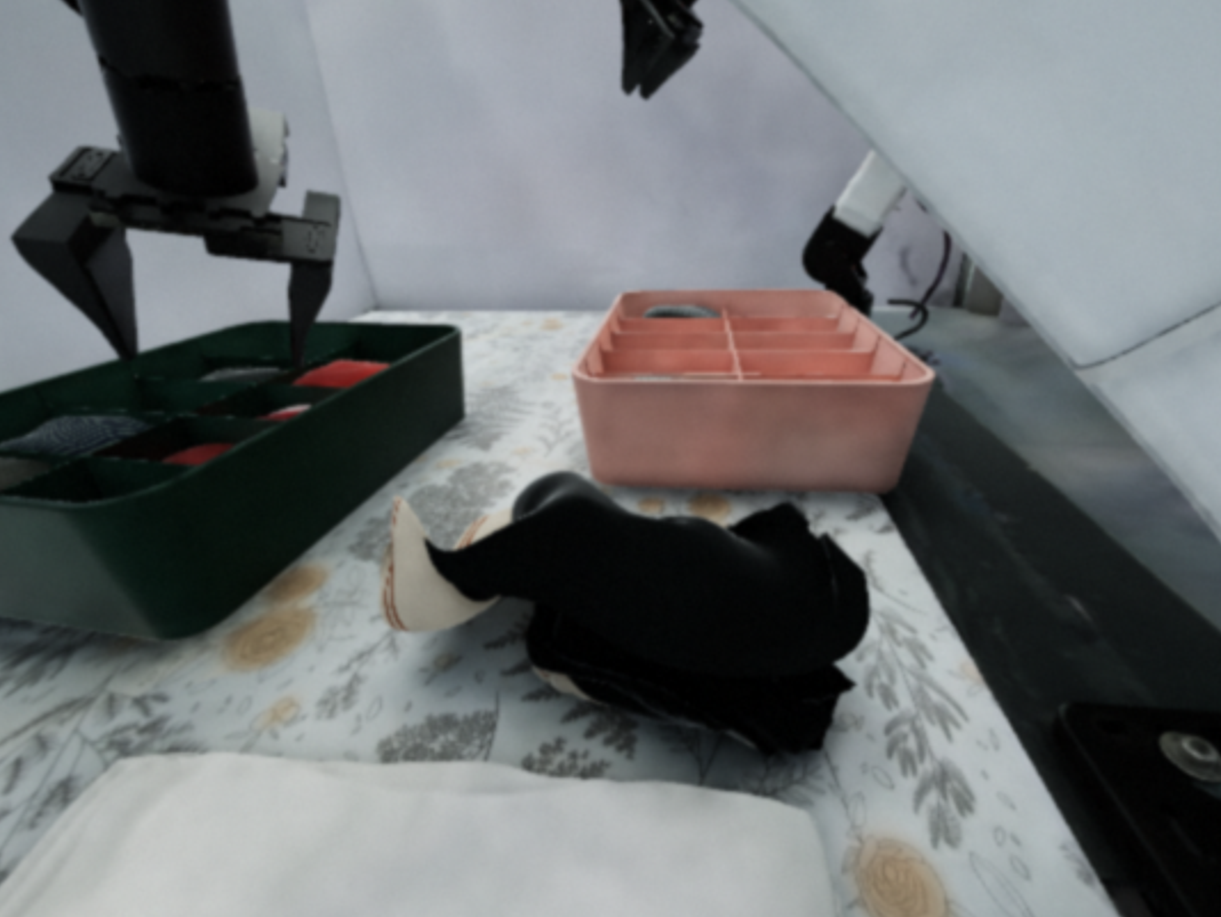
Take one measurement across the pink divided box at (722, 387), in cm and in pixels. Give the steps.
True size: about 22.2 cm
Opposite edges: (573, 383), (928, 394)
Size in the image = sqrt((928 - 573)^2 + (394 - 383)^2) = 355 px
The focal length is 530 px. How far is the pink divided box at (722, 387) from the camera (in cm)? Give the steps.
Depth = focal length * true size / size in the image = 530 * 22.2 / 355 = 33.1 cm
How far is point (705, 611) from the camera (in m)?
0.193
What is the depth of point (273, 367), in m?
0.467
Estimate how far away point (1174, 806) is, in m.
0.174
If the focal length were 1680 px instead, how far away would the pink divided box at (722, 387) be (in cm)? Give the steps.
Depth = focal length * true size / size in the image = 1680 * 22.2 / 355 = 105.1 cm
